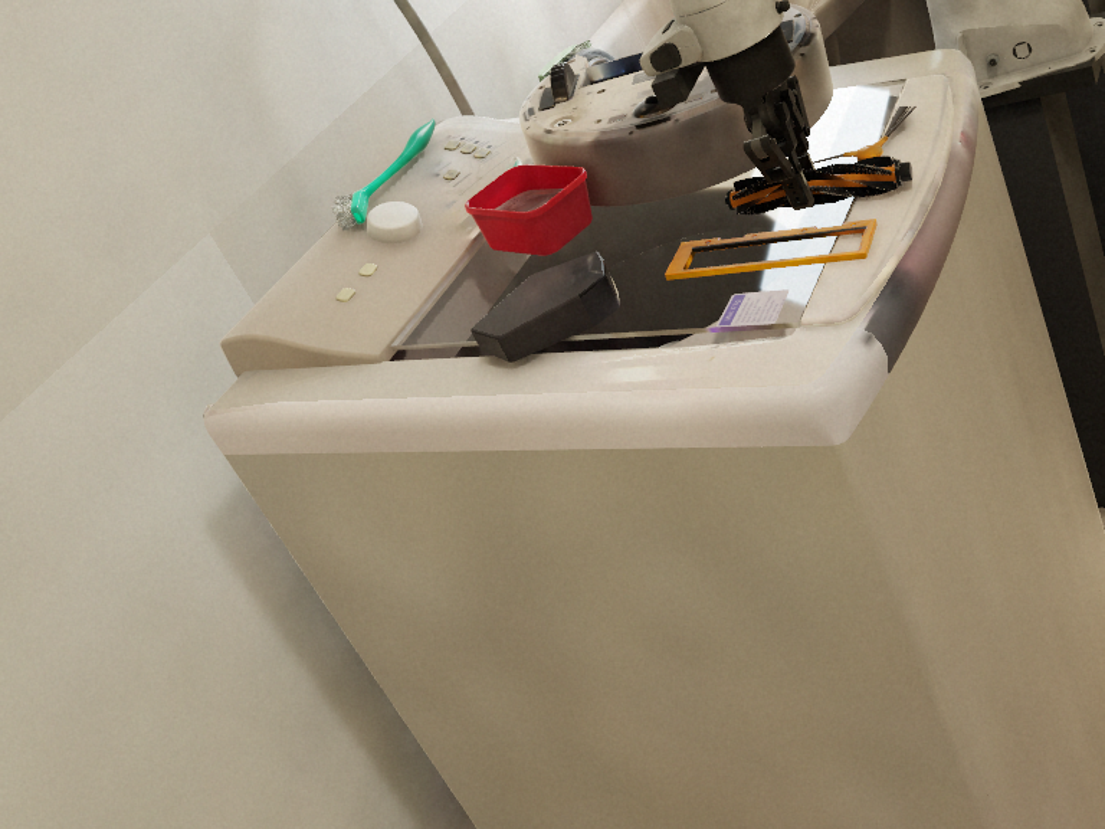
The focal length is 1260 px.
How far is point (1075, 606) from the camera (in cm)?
143.9
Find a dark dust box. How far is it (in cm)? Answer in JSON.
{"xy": [577, 287], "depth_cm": 116.8}
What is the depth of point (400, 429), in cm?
119.8
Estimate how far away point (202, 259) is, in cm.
150.0
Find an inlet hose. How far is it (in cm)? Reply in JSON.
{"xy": [412, 17], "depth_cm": 171.1}
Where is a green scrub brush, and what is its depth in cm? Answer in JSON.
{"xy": [354, 210], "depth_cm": 145.2}
